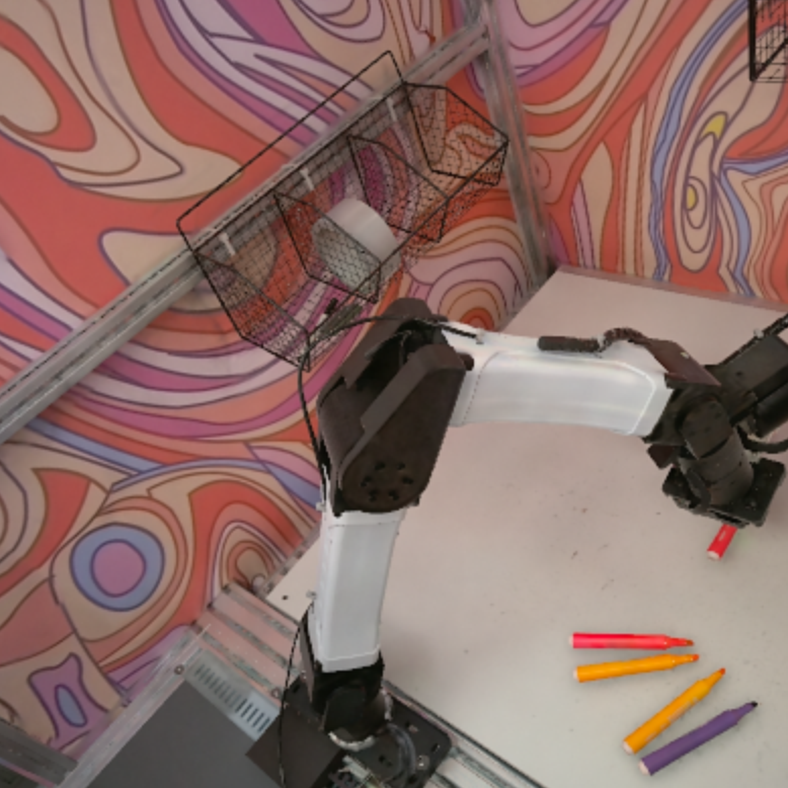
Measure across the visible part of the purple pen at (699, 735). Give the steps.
Real size ≈ 12.3 cm
Edges: (640, 770), (757, 703)
Size in pixels = √((757 - 640)² + (770 - 703)²) = 135 px
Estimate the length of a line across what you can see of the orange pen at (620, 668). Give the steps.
Real size ≈ 12.2 cm
Edges: (573, 675), (698, 657)
Size in pixels = √((698 - 573)² + (675 - 657)²) = 126 px
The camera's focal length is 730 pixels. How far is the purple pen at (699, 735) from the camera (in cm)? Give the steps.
Distance from the camera = focal length · real size / size in pixels = 730 · 12.3 / 135 = 66.5 cm
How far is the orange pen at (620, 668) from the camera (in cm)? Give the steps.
Distance from the camera = focal length · real size / size in pixels = 730 · 12.2 / 126 = 70.7 cm
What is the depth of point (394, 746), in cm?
72.4
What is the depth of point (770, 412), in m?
0.60
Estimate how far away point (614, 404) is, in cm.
53.6
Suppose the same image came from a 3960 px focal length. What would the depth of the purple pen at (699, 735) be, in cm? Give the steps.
Distance from the camera = focal length · real size / size in pixels = 3960 · 12.3 / 135 = 360.8 cm
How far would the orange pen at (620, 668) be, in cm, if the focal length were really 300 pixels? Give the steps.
Distance from the camera = focal length · real size / size in pixels = 300 · 12.2 / 126 = 29.0 cm
